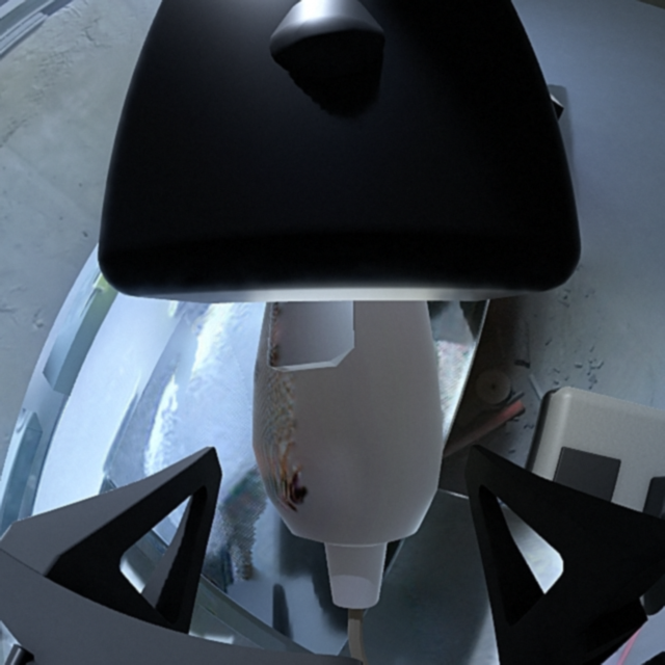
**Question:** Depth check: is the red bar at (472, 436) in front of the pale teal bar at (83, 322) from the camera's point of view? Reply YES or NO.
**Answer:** NO

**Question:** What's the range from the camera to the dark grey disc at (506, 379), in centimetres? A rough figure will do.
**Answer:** It's about 81 centimetres away.

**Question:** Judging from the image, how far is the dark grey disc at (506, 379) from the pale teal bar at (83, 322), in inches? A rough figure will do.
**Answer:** Roughly 36 inches.

